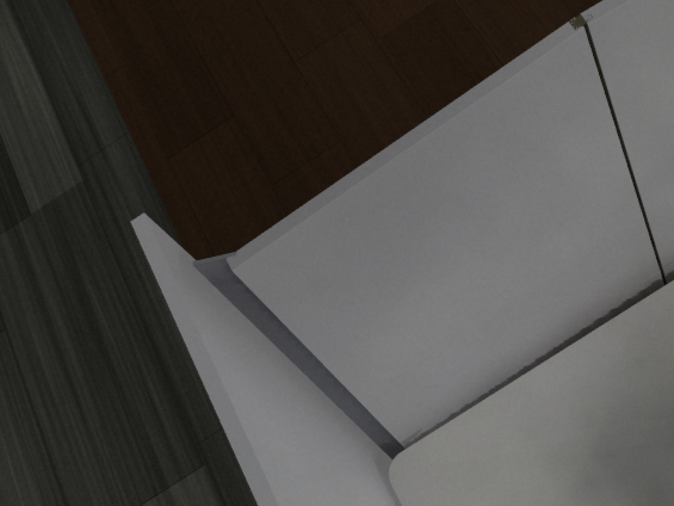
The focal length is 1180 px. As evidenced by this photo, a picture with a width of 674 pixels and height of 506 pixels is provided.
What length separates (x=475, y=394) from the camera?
1.446 metres

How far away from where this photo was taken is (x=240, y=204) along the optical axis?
2.684 m

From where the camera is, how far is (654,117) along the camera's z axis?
46.69 inches

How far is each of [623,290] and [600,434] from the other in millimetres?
183

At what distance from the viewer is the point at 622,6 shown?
1044mm

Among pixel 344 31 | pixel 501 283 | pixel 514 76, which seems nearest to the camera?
pixel 514 76

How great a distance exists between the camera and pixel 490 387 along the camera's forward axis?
145.0 centimetres

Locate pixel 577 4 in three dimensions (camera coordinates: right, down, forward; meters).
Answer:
(0.527, -0.544, 2.580)

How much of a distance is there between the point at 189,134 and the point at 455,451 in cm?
159.1

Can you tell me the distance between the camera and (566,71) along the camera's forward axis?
1078 mm

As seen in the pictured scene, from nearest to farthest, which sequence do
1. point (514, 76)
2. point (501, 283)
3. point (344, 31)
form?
point (514, 76) < point (501, 283) < point (344, 31)

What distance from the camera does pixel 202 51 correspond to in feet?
9.666

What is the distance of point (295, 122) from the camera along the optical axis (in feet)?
8.964

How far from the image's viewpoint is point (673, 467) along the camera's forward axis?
1.309 m

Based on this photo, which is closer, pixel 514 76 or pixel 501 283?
pixel 514 76

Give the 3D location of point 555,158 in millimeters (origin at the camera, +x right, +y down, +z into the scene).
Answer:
(217, -94, 1167)

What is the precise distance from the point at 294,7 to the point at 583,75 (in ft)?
6.174

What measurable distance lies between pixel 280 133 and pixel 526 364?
1398 millimetres

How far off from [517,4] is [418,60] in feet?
0.830

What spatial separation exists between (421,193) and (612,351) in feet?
1.370

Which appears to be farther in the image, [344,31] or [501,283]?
[344,31]

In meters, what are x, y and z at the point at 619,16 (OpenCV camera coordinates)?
(0.253, -0.212, 1.052)
